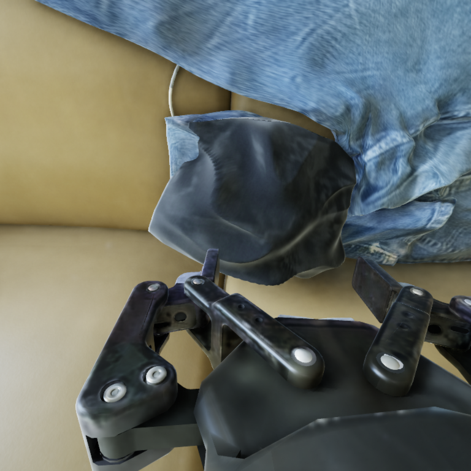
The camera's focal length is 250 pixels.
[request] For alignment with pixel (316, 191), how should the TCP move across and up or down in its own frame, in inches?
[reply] right: 1.7 inches / up: 1.1 inches
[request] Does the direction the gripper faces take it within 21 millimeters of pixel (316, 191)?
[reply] nope
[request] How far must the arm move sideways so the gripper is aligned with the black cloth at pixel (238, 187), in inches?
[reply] left: 1.2 inches
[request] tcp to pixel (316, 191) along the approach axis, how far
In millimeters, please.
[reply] 86 millimeters
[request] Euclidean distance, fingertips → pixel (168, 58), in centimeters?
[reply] 21.0 centimeters
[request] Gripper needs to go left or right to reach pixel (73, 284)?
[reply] left
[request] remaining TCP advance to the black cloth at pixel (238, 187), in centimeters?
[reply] 7.8 centimeters
